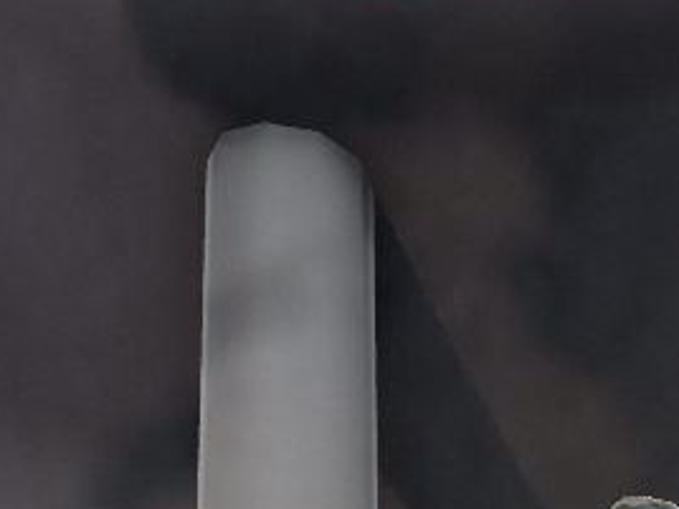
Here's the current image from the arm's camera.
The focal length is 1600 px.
[INFO] lens-to-surface at (x=583, y=198) distance: 0.097 metres.
[INFO] the surface at (x=214, y=479) ↔ the surface at (x=49, y=302) distance: 0.033 metres.
[INFO] the surface at (x=97, y=507) z distance from camera: 0.141 metres.
[INFO] camera-to-surface at (x=49, y=302) distance: 0.117 metres.
[INFO] range to the surface at (x=59, y=170): 0.103 metres.
[INFO] deeper object, the surface at (x=92, y=472) vs the surface at (x=214, y=479): The surface at (x=92, y=472).
[INFO] the surface at (x=297, y=376) depth: 0.088 metres.
